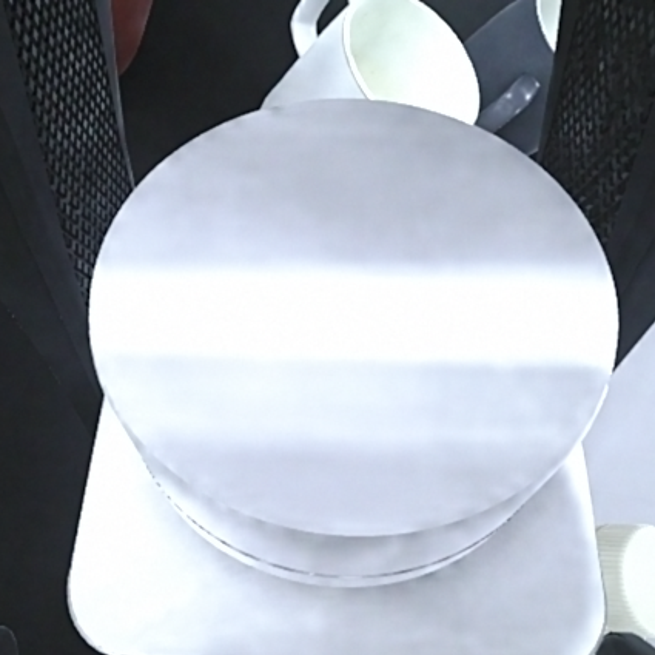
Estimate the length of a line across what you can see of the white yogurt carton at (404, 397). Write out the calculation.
True span ~ 3.4 cm
Edge pixels: (100, 382), (599, 407)
Span in pixels = sqrt((599 - 100)**2 + (407 - 382)**2) = 500 px
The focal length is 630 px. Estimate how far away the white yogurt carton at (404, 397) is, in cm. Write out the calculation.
Depth = focal length * true span / span in pixels = 630 * 3.4 / 500 = 4.3 cm
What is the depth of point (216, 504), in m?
0.041
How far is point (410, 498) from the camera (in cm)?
4.0
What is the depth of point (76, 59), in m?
0.070
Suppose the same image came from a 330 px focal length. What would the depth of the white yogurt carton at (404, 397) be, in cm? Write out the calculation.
Depth = focal length * true span / span in pixels = 330 * 3.4 / 500 = 2.2 cm
